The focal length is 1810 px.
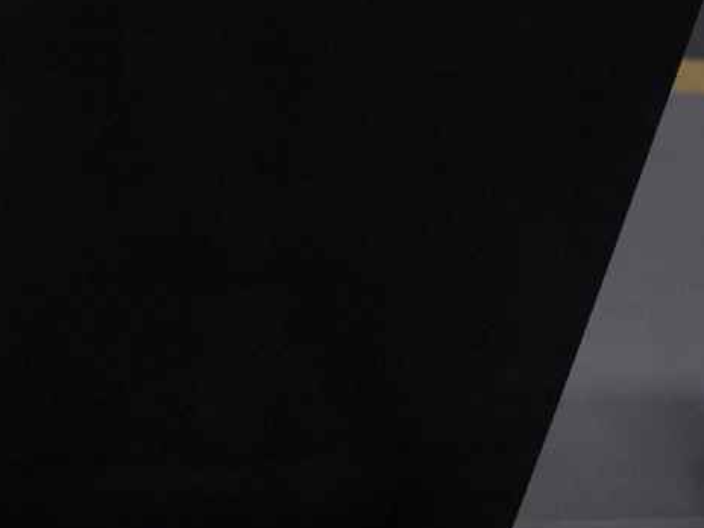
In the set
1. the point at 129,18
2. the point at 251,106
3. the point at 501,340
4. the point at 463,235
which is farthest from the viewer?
the point at 501,340

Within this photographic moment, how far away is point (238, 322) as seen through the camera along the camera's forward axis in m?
1.798

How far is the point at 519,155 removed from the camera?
1742 millimetres

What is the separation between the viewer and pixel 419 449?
2.002 meters

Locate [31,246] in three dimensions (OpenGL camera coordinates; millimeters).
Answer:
(-297, 16, -1664)

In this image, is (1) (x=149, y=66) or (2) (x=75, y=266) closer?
(1) (x=149, y=66)

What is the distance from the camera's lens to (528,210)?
5.887 ft

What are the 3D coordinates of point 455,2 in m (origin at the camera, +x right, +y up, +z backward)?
(0.091, 0.230, -1.599)

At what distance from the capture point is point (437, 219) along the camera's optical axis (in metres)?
1.770

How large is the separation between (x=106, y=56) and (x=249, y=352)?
40.8cm

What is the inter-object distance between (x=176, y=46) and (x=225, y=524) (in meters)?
0.659

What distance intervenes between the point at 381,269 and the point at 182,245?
8.23 inches

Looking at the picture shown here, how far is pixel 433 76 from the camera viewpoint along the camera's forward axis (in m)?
1.648

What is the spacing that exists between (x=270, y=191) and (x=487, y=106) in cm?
21.5

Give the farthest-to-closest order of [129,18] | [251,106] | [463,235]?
1. [463,235]
2. [251,106]
3. [129,18]

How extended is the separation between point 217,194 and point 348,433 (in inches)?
15.23

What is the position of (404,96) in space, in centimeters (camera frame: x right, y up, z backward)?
(4.7, 15.2, -165.5)

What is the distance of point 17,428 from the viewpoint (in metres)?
1.826

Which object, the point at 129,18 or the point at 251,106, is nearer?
the point at 129,18

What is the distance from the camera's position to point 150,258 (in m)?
1.712

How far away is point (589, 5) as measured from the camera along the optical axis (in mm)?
1641

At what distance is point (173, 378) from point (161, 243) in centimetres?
18.7

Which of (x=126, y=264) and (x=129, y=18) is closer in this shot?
(x=129, y=18)
